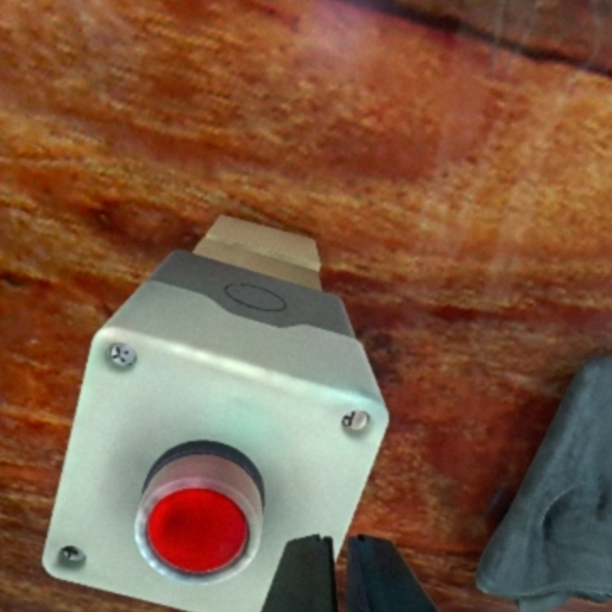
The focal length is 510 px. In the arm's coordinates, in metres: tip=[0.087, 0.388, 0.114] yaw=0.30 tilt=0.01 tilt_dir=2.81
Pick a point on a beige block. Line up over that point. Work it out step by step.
Beige block: pixel (227, 227)
Going straight down, the gripper lands at: (322, 456)
Gap right in the picture ~ -0.040 m
Gap up in the picture ~ 0.025 m
Picture right, in the arm's axes = (cos(yaw), sin(yaw)) = (cos(0.30), sin(0.30)) = (0.955, 0.296)
Picture up, in the arm's axes = (-sin(yaw), cos(yaw)) = (-0.296, 0.955)
Move = gap right * picture right + gap up * picture up = -0.040 * (0.955, 0.296) + 0.025 * (-0.296, 0.955) = (-0.046, 0.012) m
Goal = tip + move = (0.087, 0.388) + (-0.046, 0.012) = (0.041, 0.400) m
Length of the move = sqrt((-0.046)**2 + 0.012**2) = 0.048 m
Lined up before moving (within 0.02 m)? 0.048 >= 0.02, so no
